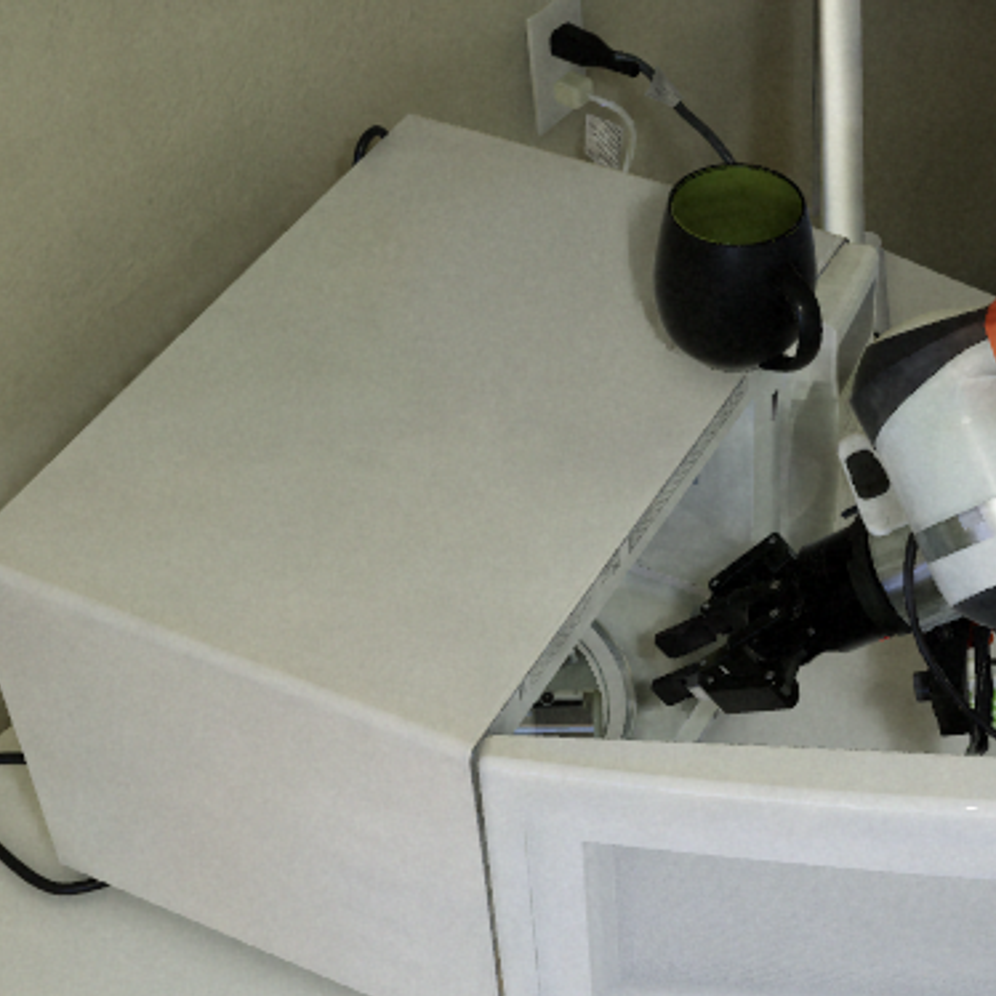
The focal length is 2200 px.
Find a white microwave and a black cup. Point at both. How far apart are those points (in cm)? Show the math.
White microwave: at (275, 512), depth ≈ 132.0 cm
Black cup: at (762, 227), depth ≈ 142.5 cm
Gap in the image plane ≈ 35.2 cm
Depth gap = 142.5 − 132.0 = 10.5 cm
Total distance = √(gap in the image plane² + depth gap²) = √(35.2² + 10.5²) = 36.7 cm
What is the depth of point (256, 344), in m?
1.431
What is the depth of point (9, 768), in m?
1.588
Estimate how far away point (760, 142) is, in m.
2.260
